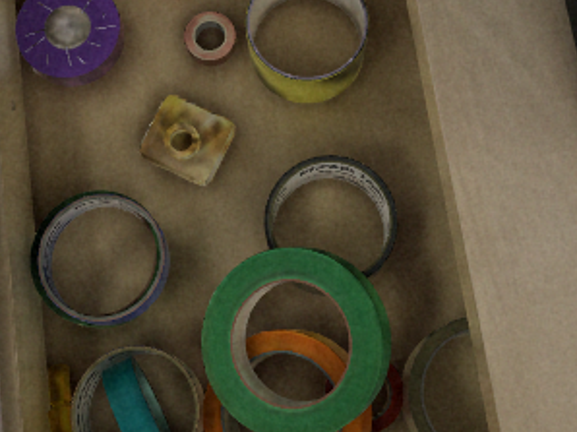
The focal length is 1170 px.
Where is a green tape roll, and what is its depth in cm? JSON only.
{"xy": [334, 276], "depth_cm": 71.4}
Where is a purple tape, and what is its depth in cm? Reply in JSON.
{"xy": [55, 41], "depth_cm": 82.5}
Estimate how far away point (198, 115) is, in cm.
81.5
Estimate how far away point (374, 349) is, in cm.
70.1
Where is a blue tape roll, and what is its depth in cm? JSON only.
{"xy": [64, 214], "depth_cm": 76.2}
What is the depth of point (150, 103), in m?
0.84
